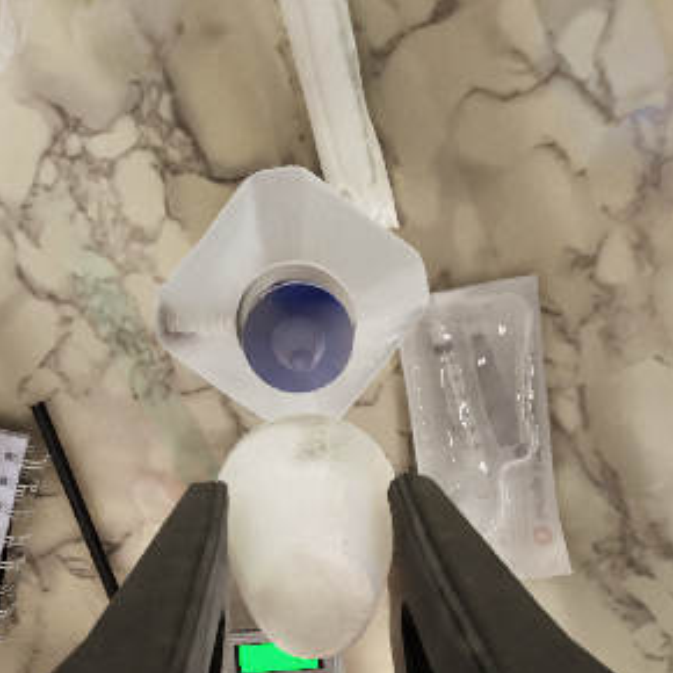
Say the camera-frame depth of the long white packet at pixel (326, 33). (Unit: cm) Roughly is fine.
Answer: 32 centimetres
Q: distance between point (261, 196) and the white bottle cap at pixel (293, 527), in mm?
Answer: 114 millimetres
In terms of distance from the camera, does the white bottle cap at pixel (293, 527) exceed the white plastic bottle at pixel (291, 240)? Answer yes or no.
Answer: no
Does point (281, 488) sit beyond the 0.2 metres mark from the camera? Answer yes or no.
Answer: no
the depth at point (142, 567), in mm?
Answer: 71 millimetres
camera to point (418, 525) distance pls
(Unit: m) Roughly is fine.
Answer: 0.08 metres
